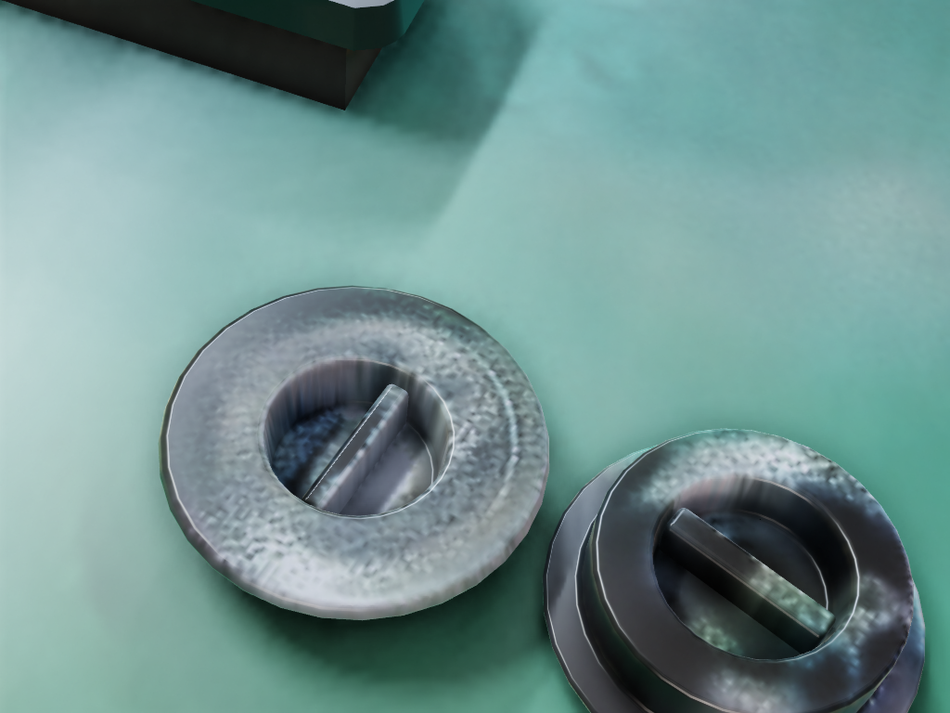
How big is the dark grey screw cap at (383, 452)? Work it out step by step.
True size ≈ 5.8 cm
Edge pixels: (158, 452), (548, 452)
Size in pixels = 548 − 158 = 390 px
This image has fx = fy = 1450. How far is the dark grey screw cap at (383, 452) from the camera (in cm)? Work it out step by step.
Depth = focal length × true size / size in pixels = 1450 × 5.8 / 390 = 21.6 cm
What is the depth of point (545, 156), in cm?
28.0
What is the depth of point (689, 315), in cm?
26.0
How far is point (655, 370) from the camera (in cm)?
25.2
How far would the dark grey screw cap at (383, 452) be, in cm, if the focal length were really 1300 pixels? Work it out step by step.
Depth = focal length × true size / size in pixels = 1300 × 5.8 / 390 = 19.3 cm
